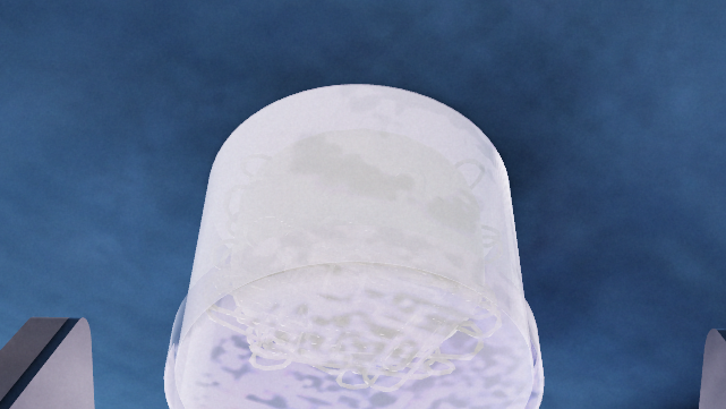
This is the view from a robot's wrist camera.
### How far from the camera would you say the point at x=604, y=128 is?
191 millimeters

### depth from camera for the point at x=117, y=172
200 millimeters

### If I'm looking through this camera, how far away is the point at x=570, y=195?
203 millimeters

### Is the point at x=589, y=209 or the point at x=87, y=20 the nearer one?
the point at x=87, y=20

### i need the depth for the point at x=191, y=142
195 millimeters

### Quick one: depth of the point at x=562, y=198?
203 millimeters

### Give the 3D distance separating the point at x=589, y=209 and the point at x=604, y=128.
20 millimeters

